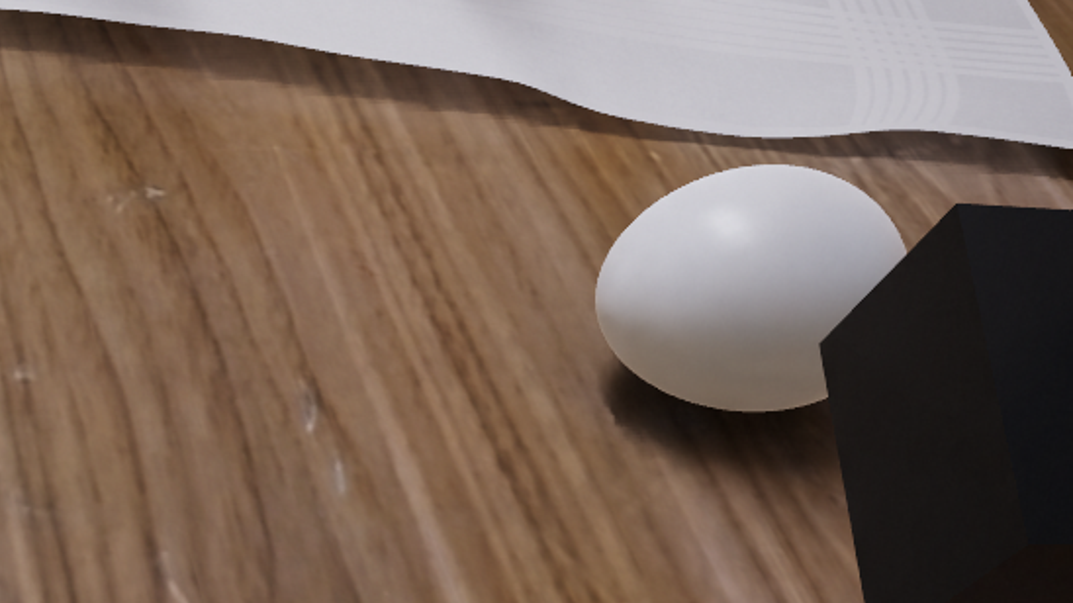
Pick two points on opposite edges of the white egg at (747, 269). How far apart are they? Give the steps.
Real size ≈ 4.6 cm
Edge pixels: (678, 397), (803, 168)
Size in the image = sqrt((803 - 678)^2 + (397 - 168)^2) = 261 px
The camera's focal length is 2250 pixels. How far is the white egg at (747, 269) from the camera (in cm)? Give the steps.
Depth = focal length * real size / size in the image = 2250 * 4.6 / 261 = 39.7 cm
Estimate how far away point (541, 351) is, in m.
0.421
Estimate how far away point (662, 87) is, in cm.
49.9
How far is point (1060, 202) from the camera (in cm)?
49.6
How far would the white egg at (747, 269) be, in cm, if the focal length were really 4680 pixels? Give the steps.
Depth = focal length * real size / size in the image = 4680 * 4.6 / 261 = 82.5 cm
